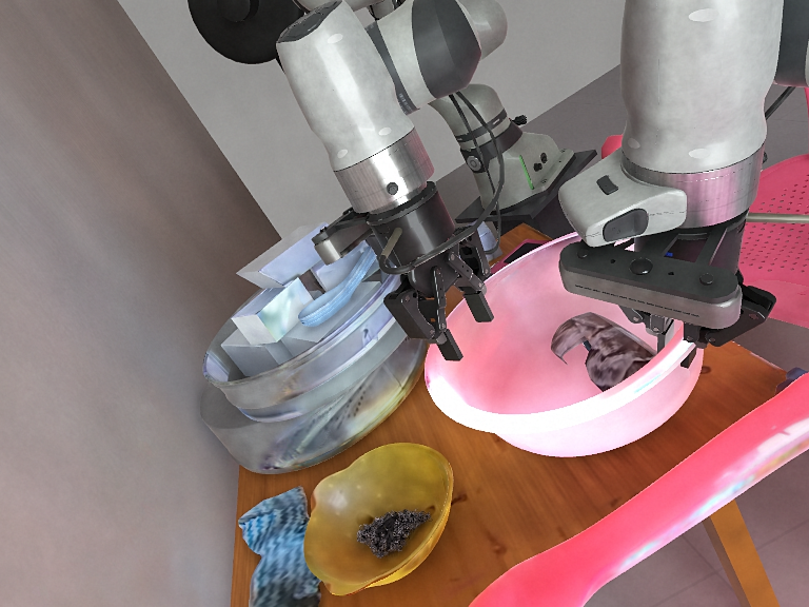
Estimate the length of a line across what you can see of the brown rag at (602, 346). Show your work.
Actual span ≈ 6.6 cm
Endpoints: (586, 368), (619, 325)
Span in the image = √((619 − 586)² + (368 − 325)²) = 54 px
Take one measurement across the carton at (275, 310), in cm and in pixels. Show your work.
Actual span ≈ 11.6 cm
Endpoints: (245, 337), (304, 287)
Span in the image = √((304 − 245)² + (337 − 287)²) = 77 px
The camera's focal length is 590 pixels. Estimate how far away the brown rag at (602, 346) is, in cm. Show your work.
Distance = focal length × actual span ÷ span in the image = 590 × 6.6 ÷ 54 = 72.1 cm
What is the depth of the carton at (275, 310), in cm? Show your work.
Distance = focal length × actual span ÷ span in the image = 590 × 11.6 ÷ 77 = 88.9 cm
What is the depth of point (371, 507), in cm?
71.9
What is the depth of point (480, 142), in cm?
117.9
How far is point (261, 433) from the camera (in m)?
0.86
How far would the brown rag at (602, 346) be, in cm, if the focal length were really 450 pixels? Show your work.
Distance = focal length × actual span ÷ span in the image = 450 × 6.6 ÷ 54 = 55.0 cm
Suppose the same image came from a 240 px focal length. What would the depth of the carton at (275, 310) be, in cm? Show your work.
Distance = focal length × actual span ÷ span in the image = 240 × 11.6 ÷ 77 = 36.2 cm
